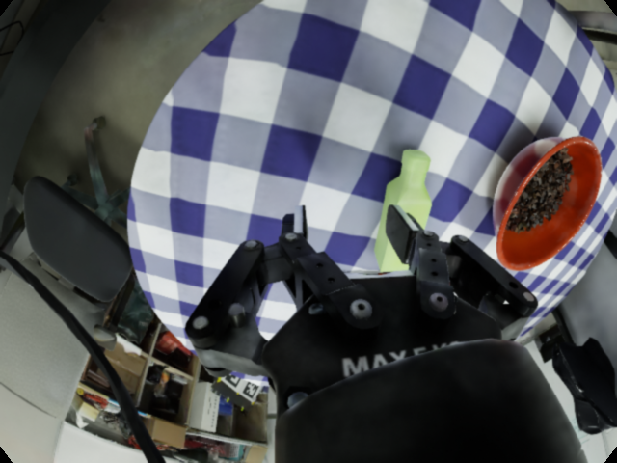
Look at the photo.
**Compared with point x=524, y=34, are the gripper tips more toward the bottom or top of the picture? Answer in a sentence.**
The gripper tips are closer to the bottom edge than point x=524, y=34.

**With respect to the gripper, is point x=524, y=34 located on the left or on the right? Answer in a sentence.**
From the hand's current position, point x=524, y=34 is to the right.

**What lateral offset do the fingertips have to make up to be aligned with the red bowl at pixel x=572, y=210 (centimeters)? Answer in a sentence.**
Seen from the wrist camera, the red bowl at pixel x=572, y=210 is offset from the fingertips by 29 cm right.

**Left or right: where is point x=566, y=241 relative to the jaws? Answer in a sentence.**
Aligning the TCP with point x=566, y=241 requires a shift to the right.

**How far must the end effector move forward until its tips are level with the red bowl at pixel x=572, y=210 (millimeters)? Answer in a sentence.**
The approach depth from the fingertips to the red bowl at pixel x=572, y=210 is about 20 mm.

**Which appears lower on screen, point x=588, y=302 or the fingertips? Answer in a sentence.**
Point x=588, y=302 is lower in the shot.

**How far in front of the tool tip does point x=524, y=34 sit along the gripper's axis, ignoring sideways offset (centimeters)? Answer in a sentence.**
Moving straight along its axis, the tool tip reaches the level of point x=524, y=34 after 3 cm.

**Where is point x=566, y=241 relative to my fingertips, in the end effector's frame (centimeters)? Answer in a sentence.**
Move the gripper 29 cm right, 3 cm down and 1 cm forward.

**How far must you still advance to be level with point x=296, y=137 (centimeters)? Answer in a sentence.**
In the pointing direction, the distance still to close between the jaws and point x=296, y=137 is 5 cm.

